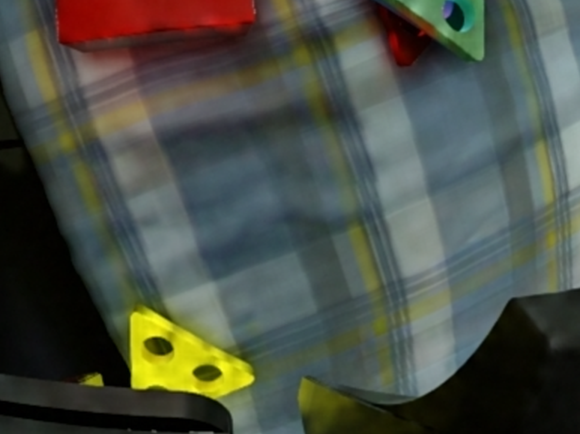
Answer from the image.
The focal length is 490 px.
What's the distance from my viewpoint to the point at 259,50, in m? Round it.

Approximately 0.16 m.

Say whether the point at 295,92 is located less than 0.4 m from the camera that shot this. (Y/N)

Y.

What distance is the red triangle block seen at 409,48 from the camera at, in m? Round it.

Roughly 0.16 m from the viewpoint.

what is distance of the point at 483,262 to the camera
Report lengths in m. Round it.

0.20 m from the camera.

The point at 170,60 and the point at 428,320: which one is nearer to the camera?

The point at 170,60 is nearer the lens.

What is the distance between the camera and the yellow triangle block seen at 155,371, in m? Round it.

I'd estimate 0.17 m.

